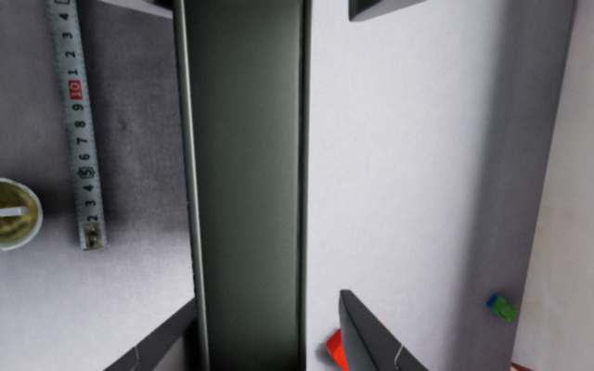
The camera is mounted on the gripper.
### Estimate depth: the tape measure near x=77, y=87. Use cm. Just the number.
19.6

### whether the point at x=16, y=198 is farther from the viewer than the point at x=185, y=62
Yes.

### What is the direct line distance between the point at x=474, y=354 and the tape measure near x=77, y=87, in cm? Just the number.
46.6

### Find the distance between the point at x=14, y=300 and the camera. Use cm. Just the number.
21.4

